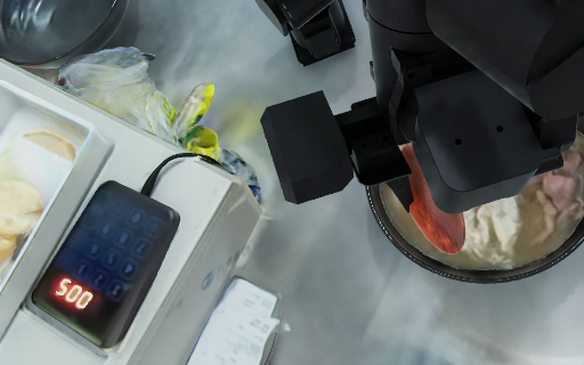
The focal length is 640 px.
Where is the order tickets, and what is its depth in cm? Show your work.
Pixel: (237, 329)
Opposite edges: (207, 317), (274, 345)
Apparent size = √((274 − 207)² + (345 − 317)²) = 73 px
Real size ≈ 7.1 cm
Distance = focal length × real size ÷ apparent size = 640 × 7.1 ÷ 73 = 62.2 cm
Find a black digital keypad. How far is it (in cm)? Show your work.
Pixel: (104, 297)
Opposite edges: (73, 330), (141, 194)
Apparent size = √((141 − 73)² + (330 − 194)²) = 152 px
Real size ≈ 12.7 cm
Distance = focal length × real size ÷ apparent size = 640 × 12.7 ÷ 152 = 53.5 cm
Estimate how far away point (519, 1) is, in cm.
21.6
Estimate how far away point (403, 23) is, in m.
0.292
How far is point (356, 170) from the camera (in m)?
0.362
